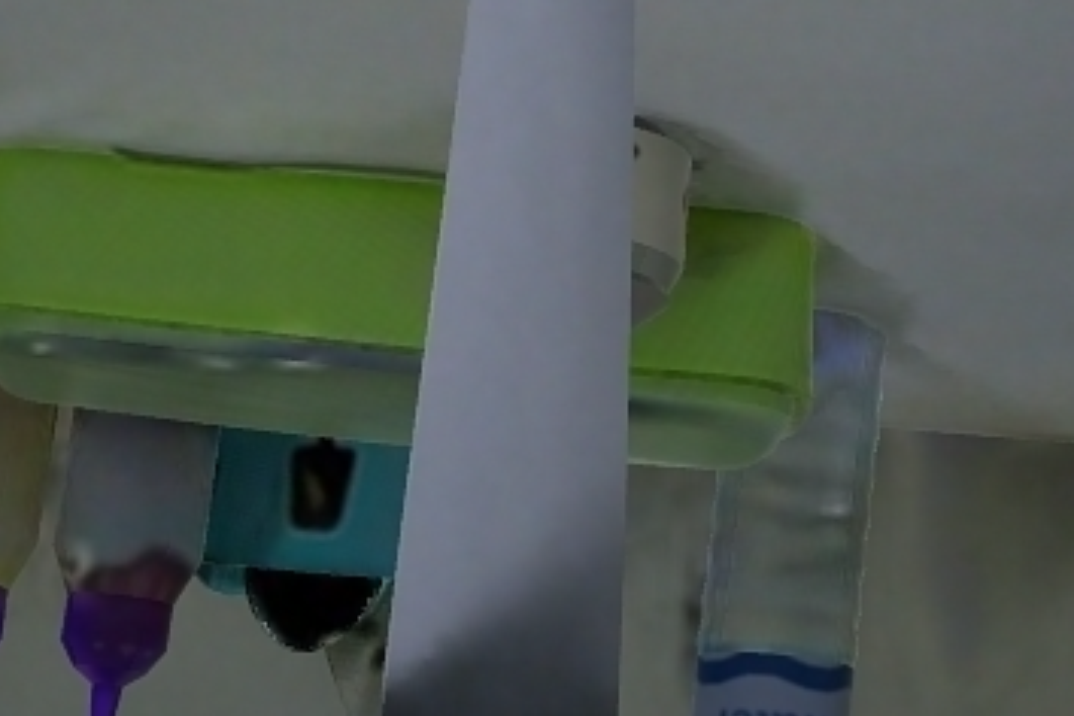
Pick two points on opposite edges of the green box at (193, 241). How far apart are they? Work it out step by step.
True size: about 6.0 cm
Edge pixels: (190, 330), (197, 164)
Apparent size = sqrt((197 - 190)^2 + (330 - 164)^2) = 166 px
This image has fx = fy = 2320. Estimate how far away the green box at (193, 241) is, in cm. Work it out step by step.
Distance from the camera = focal length * true size / apparent size = 2320 * 6.0 / 166 = 83.9 cm
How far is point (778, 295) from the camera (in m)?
0.797
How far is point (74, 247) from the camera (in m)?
0.801
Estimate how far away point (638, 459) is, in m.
0.857
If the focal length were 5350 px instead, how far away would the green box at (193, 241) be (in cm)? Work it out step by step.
Distance from the camera = focal length * true size / apparent size = 5350 * 6.0 / 166 = 193.4 cm
